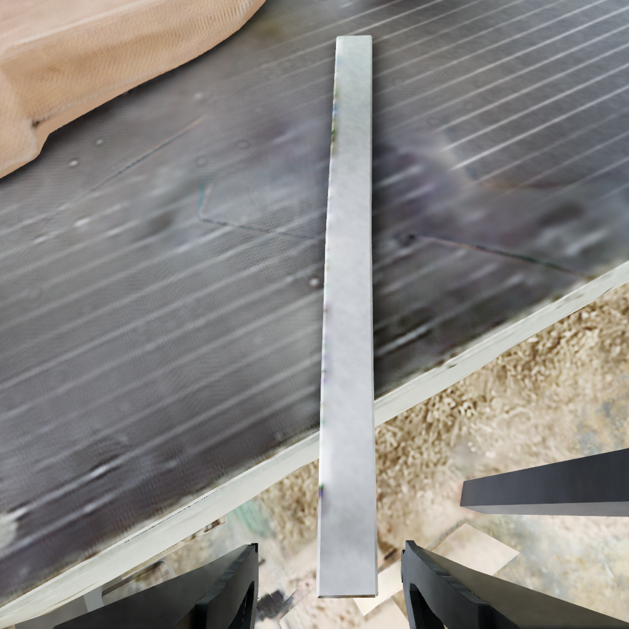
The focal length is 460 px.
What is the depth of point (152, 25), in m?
0.229
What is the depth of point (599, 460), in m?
0.540
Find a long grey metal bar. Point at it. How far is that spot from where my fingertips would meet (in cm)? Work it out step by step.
Where the fingertips would meet: pixel (330, 561), depth ≈ 14.7 cm
Long grey metal bar: pixel (344, 299), depth ≈ 19.0 cm
Ahead = object depth − fingertip depth = 19.0 − 14.7 = 4.3 cm
Right of the fingertips ≈ 0.7 cm
Down from the fingertips ≈ -8.6 cm
Straight-line distance = √(ahead² + right² + down²) = √(4.3² + 0.7² + (-8.6)²) = 9.6 cm
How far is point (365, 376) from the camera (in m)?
0.177
